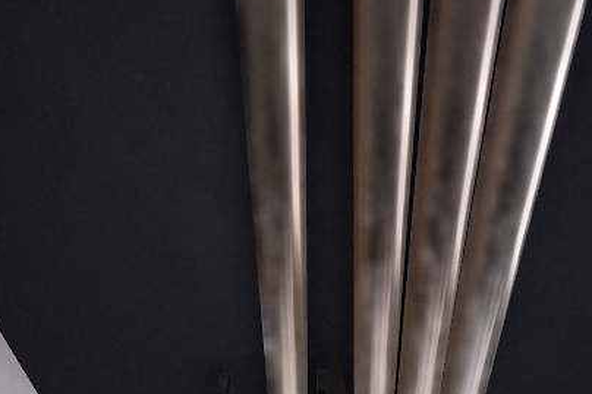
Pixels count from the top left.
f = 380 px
forward end effector travel left to the steel tube @ 431,265 (cm): 0.6
the steel tube @ 431,265 horizontal offset from tool tip (cm): right 4.2
gripper approach distance point 296,308 (cm): 0.7
point 349,224 depth (from camera) (cm): 10.9
